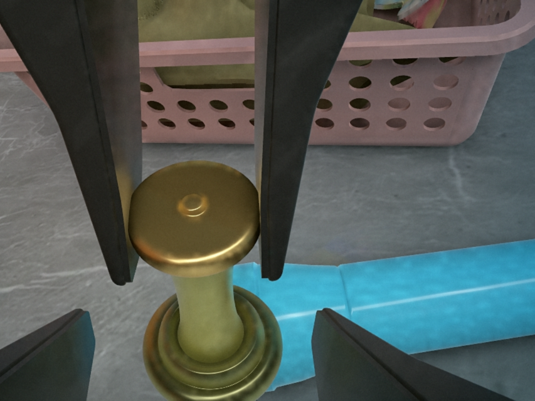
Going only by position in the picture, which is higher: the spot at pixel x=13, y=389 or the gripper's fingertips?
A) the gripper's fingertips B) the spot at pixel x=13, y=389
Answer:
A
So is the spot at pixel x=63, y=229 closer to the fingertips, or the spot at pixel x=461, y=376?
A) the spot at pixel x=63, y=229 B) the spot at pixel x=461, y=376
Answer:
B
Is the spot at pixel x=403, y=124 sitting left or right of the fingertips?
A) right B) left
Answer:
A
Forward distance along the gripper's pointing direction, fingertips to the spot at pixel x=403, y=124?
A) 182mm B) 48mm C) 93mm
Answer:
A
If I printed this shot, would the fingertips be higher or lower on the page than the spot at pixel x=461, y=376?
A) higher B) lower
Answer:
A
